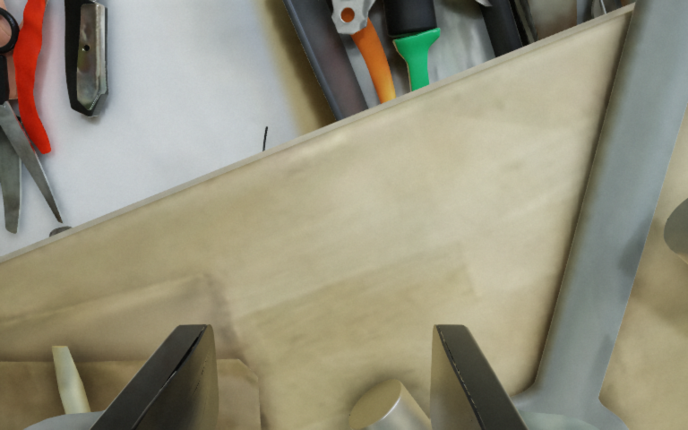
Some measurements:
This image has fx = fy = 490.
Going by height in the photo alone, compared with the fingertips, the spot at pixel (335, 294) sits higher.
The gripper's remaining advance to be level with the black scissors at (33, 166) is 0.233 metres.
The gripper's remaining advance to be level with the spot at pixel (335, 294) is 0.058 metres.
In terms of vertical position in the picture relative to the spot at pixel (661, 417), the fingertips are further up.
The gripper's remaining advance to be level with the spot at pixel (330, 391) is 0.061 metres.
